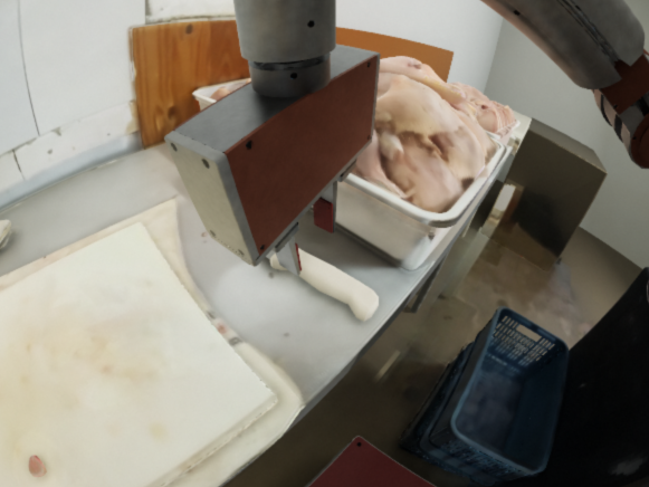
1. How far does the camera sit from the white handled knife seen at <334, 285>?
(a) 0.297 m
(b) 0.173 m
(a) 0.297 m
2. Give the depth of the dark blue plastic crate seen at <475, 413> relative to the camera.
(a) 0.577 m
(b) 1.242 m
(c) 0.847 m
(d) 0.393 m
(c) 0.847 m
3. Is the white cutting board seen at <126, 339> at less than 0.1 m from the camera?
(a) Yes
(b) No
(b) No
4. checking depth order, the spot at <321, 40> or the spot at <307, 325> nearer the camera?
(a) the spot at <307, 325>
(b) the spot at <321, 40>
(b) the spot at <321, 40>
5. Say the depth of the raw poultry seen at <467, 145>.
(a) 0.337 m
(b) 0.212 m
(a) 0.337 m
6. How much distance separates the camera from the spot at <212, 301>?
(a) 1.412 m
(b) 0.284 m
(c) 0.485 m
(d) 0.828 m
(b) 0.284 m
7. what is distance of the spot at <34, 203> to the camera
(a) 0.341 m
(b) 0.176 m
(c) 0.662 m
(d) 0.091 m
(a) 0.341 m
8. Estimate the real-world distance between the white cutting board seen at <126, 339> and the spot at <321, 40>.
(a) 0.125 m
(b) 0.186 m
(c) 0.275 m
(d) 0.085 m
(c) 0.275 m
